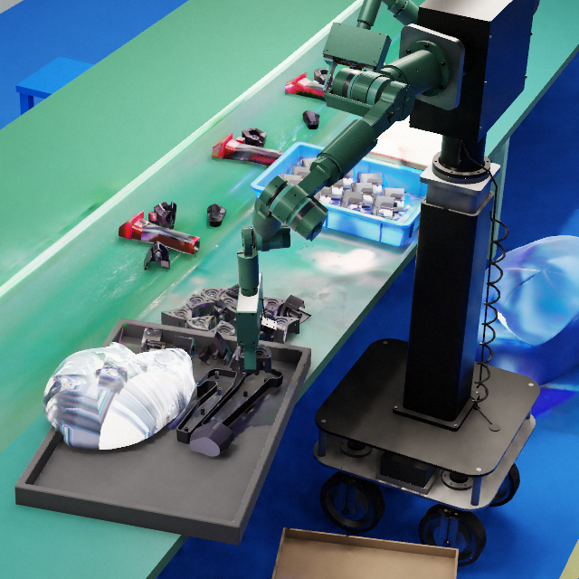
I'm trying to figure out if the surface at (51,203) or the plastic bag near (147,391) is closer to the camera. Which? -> Going with the plastic bag near (147,391).
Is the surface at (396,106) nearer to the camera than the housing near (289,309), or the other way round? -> That's the surface at (396,106).
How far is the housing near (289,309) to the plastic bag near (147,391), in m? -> About 0.56 m apart.
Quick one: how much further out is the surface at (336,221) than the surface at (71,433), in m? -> My estimate is 0.86 m.
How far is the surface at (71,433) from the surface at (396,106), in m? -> Somewhere around 0.94 m.
